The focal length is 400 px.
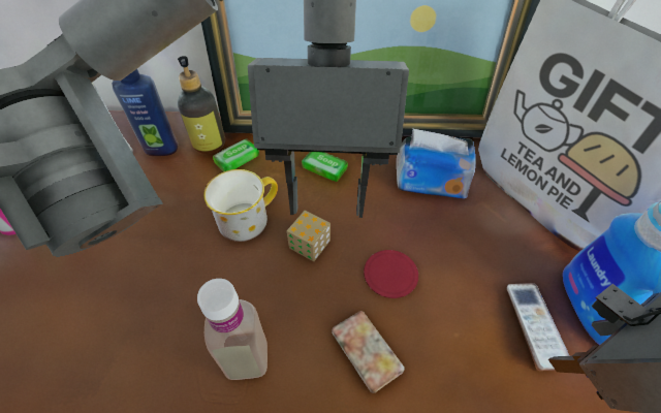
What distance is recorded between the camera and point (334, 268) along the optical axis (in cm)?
67.5

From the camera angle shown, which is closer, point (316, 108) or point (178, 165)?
point (316, 108)

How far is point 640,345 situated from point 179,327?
56.5cm

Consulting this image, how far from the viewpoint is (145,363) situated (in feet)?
1.896

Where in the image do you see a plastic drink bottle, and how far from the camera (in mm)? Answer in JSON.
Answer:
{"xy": [244, 337], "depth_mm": 466}

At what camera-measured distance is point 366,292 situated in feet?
2.125

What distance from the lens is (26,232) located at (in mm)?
296

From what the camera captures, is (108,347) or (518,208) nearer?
(108,347)

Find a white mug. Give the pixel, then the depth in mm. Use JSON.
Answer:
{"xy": [240, 198], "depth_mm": 746}

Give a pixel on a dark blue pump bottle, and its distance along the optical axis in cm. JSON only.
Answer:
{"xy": [158, 143], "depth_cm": 81.2}

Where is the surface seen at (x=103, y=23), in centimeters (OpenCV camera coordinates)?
(-16.6, -13.4, 29.4)

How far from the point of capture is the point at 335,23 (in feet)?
1.161

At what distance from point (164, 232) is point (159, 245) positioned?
0.027 metres

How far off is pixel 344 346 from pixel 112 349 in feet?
1.120

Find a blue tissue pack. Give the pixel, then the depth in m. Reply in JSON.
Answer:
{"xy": [451, 157], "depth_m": 0.732}

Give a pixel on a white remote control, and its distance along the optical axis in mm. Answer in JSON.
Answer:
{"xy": [537, 340], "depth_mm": 577}

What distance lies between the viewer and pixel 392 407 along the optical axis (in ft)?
1.777

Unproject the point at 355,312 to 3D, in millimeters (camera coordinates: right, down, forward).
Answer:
(39, 165, 627)

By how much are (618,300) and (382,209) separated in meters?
0.418

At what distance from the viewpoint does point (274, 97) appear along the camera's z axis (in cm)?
39.0

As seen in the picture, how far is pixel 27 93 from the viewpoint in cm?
31.8

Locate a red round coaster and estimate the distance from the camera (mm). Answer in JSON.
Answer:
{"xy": [389, 282], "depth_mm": 656}

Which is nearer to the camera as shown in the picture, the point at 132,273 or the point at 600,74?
the point at 600,74
